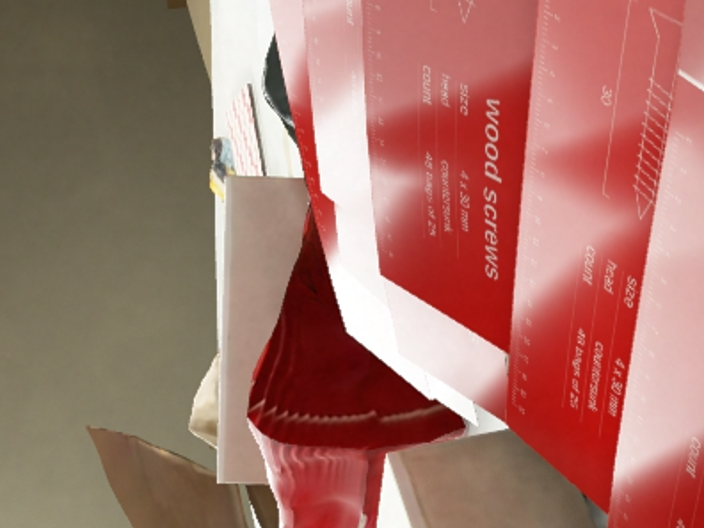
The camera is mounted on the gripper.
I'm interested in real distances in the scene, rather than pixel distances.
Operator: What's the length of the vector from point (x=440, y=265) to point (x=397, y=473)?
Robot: 10.8 cm
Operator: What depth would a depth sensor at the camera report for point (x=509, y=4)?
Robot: 39.3 cm
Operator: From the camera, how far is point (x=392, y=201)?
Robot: 50.0 cm
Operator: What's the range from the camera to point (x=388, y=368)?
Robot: 73.3 cm
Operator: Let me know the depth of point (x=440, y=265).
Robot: 49.7 cm
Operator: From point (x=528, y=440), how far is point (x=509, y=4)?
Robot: 18.8 cm
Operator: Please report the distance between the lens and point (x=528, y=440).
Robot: 48.7 cm
